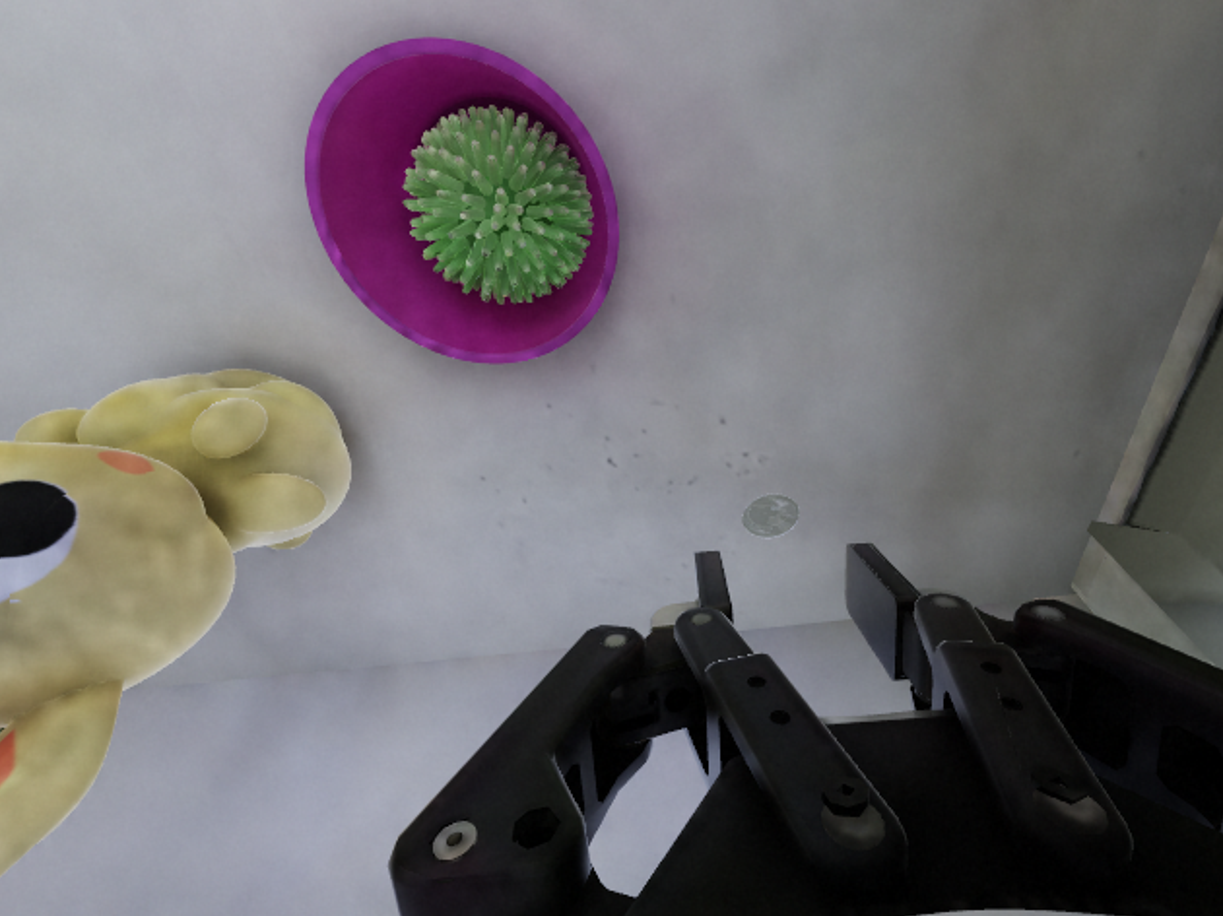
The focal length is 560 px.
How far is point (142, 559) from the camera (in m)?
0.10
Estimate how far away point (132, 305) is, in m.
0.15
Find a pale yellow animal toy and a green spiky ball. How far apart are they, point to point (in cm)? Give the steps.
Pale yellow animal toy: pixel (210, 470), depth ≈ 12.7 cm
Green spiky ball: pixel (494, 218), depth ≈ 10.7 cm
Offset across the image ≈ 8.6 cm
Depth offset = 12.7 - 10.7 = 2.0 cm
Total distance = √(offset across the image² + depth offset²) = √(8.6² + 2.0²) = 8.8 cm
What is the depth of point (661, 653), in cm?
11.8
